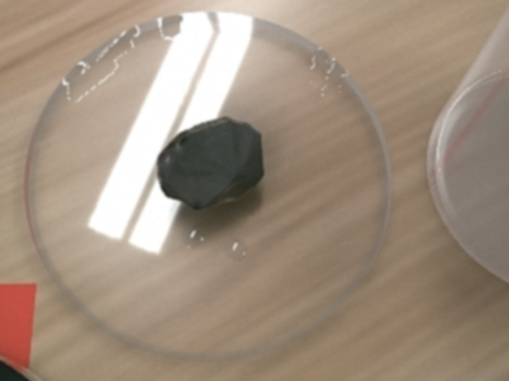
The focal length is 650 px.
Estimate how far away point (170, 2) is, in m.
0.19
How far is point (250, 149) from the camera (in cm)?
15.6
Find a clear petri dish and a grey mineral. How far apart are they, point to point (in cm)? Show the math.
Clear petri dish: at (298, 257), depth ~ 16.0 cm
Grey mineral: at (201, 175), depth ~ 15.4 cm
Gap across the image ~ 3.1 cm
Depth gap = 16.0 - 15.4 = 0.6 cm
Total distance = sqrt(gap across the image**2 + depth gap**2) = sqrt(3.1**2 + 0.6**2) = 3.2 cm
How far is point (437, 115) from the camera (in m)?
0.17
